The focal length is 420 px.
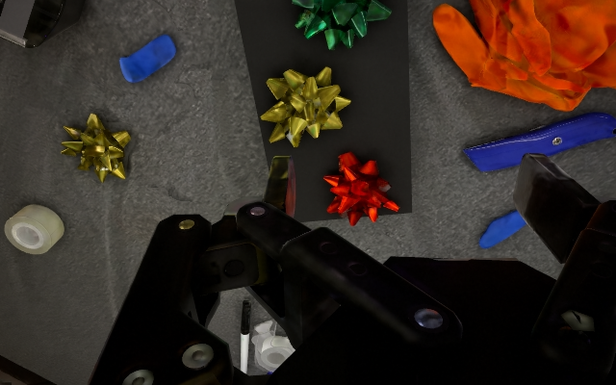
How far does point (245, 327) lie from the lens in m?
0.549

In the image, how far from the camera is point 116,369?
0.070 metres

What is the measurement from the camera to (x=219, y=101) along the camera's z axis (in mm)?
416

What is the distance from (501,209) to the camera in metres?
0.456

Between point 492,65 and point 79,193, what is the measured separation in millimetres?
451

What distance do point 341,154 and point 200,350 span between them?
31.2cm

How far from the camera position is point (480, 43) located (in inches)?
14.22

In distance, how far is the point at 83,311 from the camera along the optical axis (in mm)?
570

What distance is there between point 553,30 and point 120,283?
0.544 meters

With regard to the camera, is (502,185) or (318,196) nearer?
(318,196)

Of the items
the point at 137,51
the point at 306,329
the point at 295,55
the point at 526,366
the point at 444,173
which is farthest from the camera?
the point at 444,173

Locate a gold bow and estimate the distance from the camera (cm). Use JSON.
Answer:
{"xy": [95, 137], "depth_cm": 42.1}

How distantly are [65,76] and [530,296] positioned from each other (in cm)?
45.5

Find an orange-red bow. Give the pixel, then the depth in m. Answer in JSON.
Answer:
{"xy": [365, 193], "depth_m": 0.372}

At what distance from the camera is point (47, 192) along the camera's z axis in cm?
47.9

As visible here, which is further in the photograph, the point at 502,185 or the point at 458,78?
the point at 502,185

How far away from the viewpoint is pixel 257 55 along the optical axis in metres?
0.337

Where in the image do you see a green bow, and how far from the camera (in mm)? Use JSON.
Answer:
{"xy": [347, 11], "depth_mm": 293}

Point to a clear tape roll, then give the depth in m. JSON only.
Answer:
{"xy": [40, 226], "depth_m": 0.469}

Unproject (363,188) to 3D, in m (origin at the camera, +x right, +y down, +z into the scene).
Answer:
(0.047, -0.004, 0.357)

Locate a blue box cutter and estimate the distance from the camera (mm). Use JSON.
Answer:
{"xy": [547, 144], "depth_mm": 404}

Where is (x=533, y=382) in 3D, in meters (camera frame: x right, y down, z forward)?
(0.037, 0.031, 0.069)
